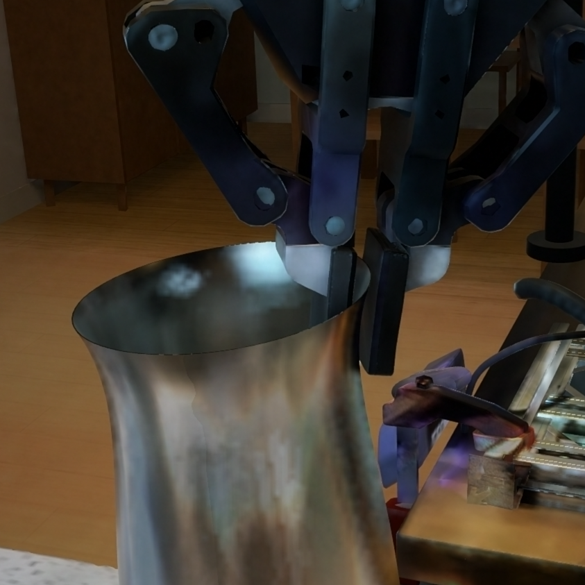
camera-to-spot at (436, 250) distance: 304 millimetres
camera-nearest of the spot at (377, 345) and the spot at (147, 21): the spot at (147, 21)
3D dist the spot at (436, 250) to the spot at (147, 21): 96 millimetres
